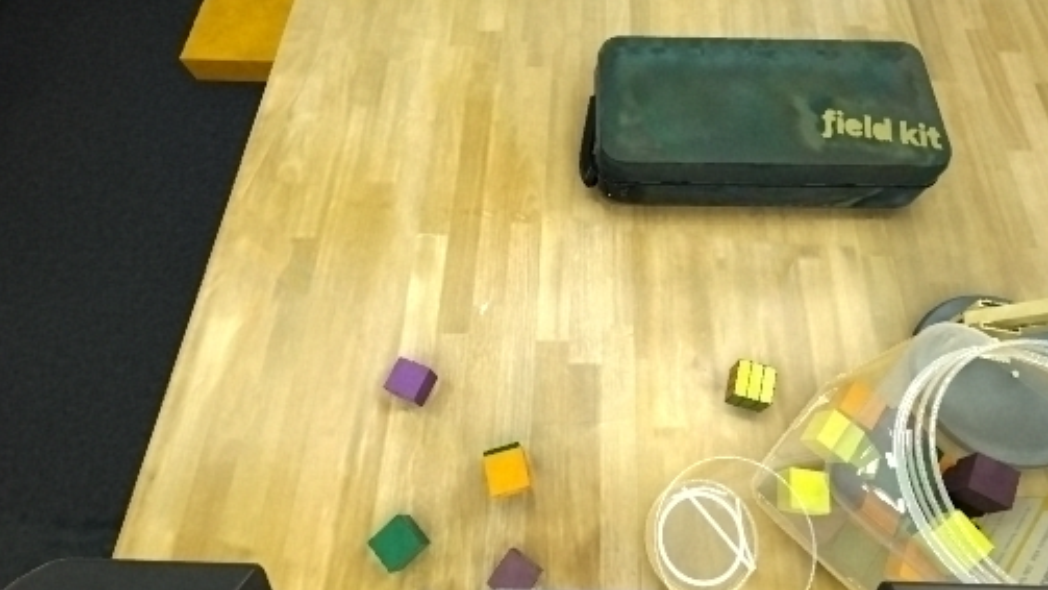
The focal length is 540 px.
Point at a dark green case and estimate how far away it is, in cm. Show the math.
Position in the image: (653, 105)
Endpoints: (585, 120), (943, 124)
Span in the image = √((943 - 585)² + (124 - 120)²) = 358 px
Physical span ≈ 29.7 cm
Distance from the camera = focal length · physical span / span in the image = 540 · 29.7 / 358 = 44.8 cm
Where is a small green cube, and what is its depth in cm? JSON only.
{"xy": [403, 534], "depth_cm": 35.9}
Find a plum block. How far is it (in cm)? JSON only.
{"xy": [982, 474], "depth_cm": 33.1}
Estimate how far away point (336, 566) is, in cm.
37.5
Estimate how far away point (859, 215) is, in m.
0.494
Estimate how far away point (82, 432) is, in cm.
108.6
